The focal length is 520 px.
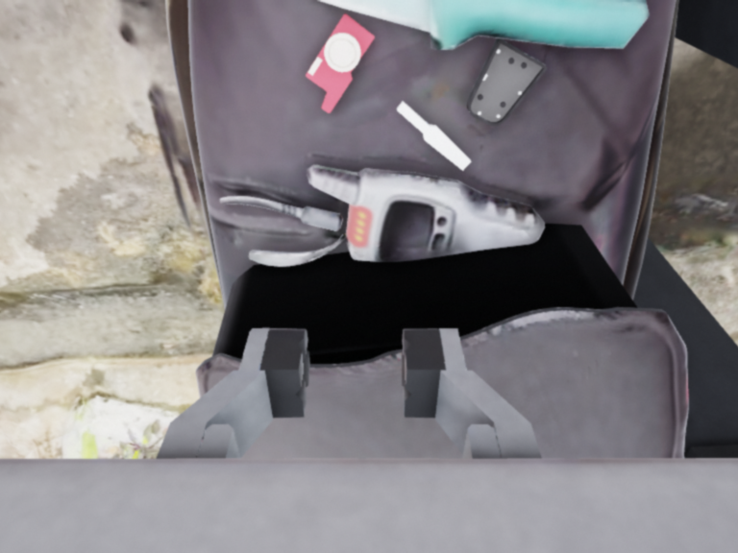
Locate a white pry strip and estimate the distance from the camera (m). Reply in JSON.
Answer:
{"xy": [431, 136], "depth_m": 0.284}

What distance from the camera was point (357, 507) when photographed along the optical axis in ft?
0.284

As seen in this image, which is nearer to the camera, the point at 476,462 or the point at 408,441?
the point at 476,462

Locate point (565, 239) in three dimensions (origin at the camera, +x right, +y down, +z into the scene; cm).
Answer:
(11.6, -2.2, 30.7)

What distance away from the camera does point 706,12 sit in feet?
1.356

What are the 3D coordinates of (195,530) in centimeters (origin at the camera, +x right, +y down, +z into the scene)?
(-2.8, 4.1, 8.4)

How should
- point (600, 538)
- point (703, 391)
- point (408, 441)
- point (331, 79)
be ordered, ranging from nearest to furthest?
point (600, 538), point (408, 441), point (331, 79), point (703, 391)

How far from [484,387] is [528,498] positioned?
0.112 ft

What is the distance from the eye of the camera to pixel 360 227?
0.298 metres

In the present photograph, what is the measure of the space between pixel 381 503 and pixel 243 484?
2.4cm

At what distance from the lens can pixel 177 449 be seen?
0.105 metres

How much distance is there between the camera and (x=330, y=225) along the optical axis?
0.988ft

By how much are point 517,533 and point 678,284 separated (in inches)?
28.18

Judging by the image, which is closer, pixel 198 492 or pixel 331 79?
pixel 198 492

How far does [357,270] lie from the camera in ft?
1.022

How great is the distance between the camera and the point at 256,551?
81 millimetres

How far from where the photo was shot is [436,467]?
0.094m

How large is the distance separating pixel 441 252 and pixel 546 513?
9.01 inches

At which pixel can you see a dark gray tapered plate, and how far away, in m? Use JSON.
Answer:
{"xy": [498, 74], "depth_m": 0.265}
